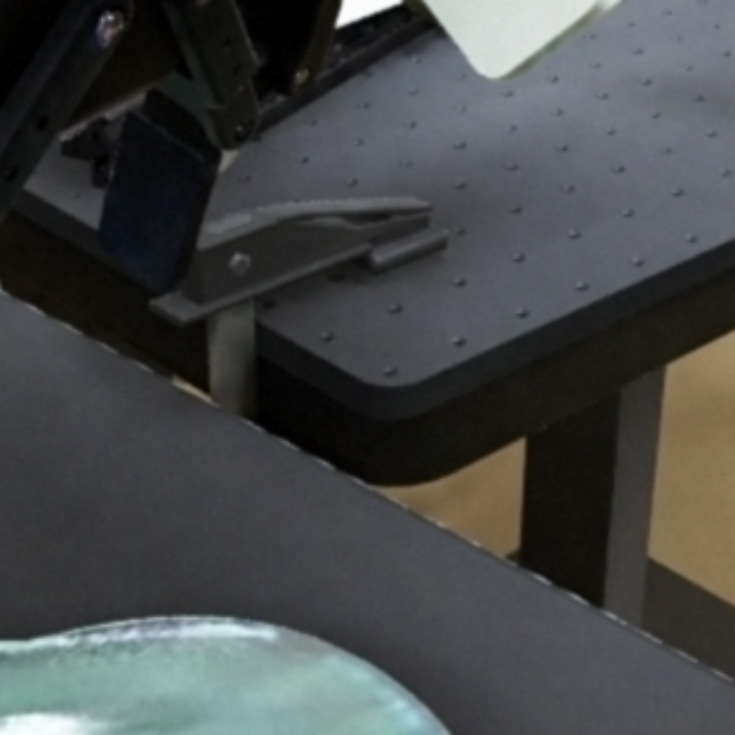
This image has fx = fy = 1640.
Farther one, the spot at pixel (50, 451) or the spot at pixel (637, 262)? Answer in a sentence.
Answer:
Between the spot at pixel (637, 262) and the spot at pixel (50, 451), the one that lies farther from the camera is the spot at pixel (637, 262).
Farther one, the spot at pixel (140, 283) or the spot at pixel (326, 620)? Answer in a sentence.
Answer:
Between the spot at pixel (326, 620) and the spot at pixel (140, 283), the one that lies farther from the camera is the spot at pixel (140, 283).
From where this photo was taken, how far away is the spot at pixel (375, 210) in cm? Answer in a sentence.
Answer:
The spot at pixel (375, 210) appears at a camera distance of 56.2 centimetres.
